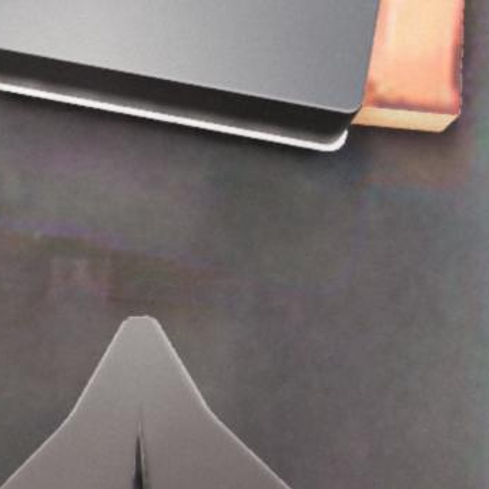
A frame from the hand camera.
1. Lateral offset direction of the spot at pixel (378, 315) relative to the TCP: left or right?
right
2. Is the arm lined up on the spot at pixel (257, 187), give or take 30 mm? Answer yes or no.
no
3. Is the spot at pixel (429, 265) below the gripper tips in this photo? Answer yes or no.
no
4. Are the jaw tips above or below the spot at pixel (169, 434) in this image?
above
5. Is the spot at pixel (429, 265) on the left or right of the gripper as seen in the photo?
right
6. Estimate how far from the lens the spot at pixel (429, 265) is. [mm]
229
